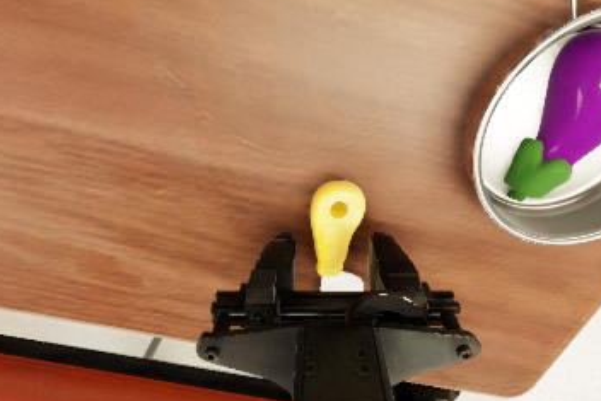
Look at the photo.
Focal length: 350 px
Operator: For alignment with the spot at pixel 192,270, is a left correction of the hand required?
Robot: Yes.
Operator: How far past the fingertips, in the pointing direction, is the spot at pixel 383,219?
Robot: 1.2 cm.
Operator: Operator question: how far should I jog the arm left/right and up/down to center on the spot at pixel 383,219?
Robot: Right 2.8 cm; up 1.2 cm.
Operator: Gripper-frame vertical error to the spot at pixel 192,270?
Robot: Down 2.1 cm.
Operator: From the tips of the fingers, how far forward along the approach axis is the spot at pixel 192,270?
Robot: 1.2 cm.
